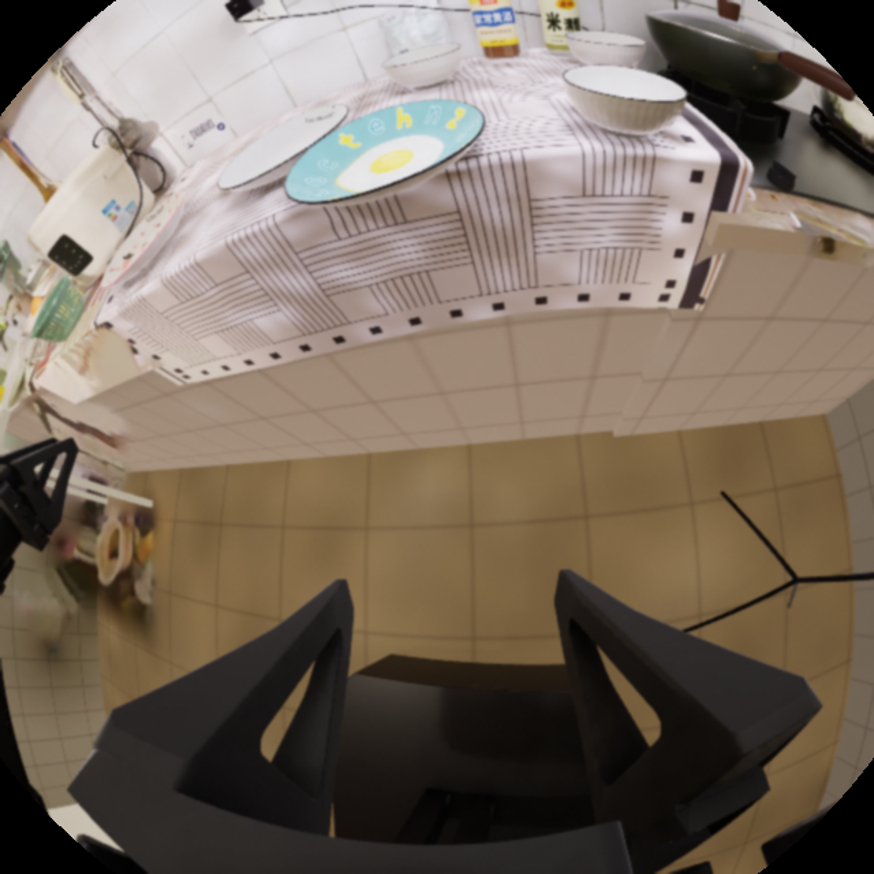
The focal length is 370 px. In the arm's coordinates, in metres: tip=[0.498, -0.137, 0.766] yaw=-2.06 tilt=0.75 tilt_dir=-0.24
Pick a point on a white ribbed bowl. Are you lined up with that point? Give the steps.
White ribbed bowl: at (638, 112)
Going straight down, the gripper lands at: (525, 567)
Error right in the picture ~ 0.172 m
Error up in the picture ~ 0.316 m
Picture right, in the arm's axes = (cos(yaw), sin(yaw)) = (cos(-2.06), sin(-2.06)) = (-0.470, -0.883)
Picture up, in the arm's axes = (-sin(yaw), cos(yaw)) = (0.883, -0.470)
Move = error right * picture right + error up * picture up = 0.172 * (-0.470, -0.883) + 0.316 * (0.883, -0.470) = (0.198, -0.300) m
Target = tip + move = (0.498, -0.137) + (0.198, -0.300) = (0.696, -0.437) m
Length of the move = sqrt(0.198**2 + (-0.300)**2) = 0.359 m
Lined up (within 0.02 m)? 0.359 >= 0.02, so no
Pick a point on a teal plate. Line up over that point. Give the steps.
Teal plate: at (395, 148)
Going straight down, the gripper lands at: (525, 567)
Error right in the picture ~ -0.048 m
Error up in the picture ~ 0.386 m
Picture right, in the arm's axes = (cos(yaw), sin(yaw)) = (cos(-2.06), sin(-2.06)) = (-0.470, -0.883)
Picture up, in the arm's axes = (-sin(yaw), cos(yaw)) = (0.883, -0.470)
Move = error right * picture right + error up * picture up = -0.048 * (-0.470, -0.883) + 0.386 * (0.883, -0.470) = (0.363, -0.139) m
Target = tip + move = (0.498, -0.137) + (0.363, -0.139) = (0.861, -0.276) m
Length of the move = sqrt(0.363**2 + (-0.139)**2) = 0.389 m
Lined up already (within 0.02 m)? 0.389 >= 0.02, so no
